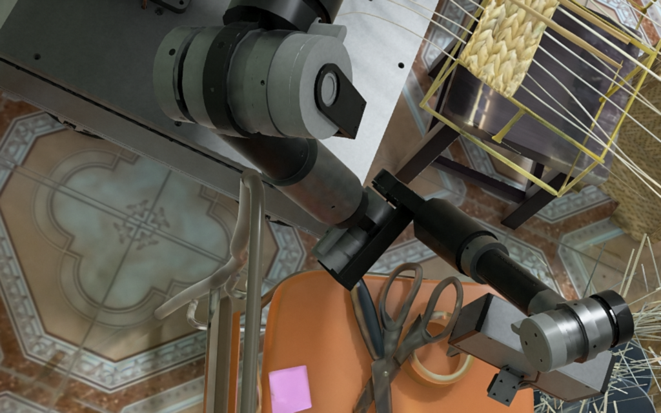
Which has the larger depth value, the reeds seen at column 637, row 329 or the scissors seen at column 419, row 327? reeds
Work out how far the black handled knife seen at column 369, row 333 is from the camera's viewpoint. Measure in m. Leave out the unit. 1.29
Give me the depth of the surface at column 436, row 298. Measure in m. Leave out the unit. 1.31
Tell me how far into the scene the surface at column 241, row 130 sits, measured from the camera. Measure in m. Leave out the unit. 0.87
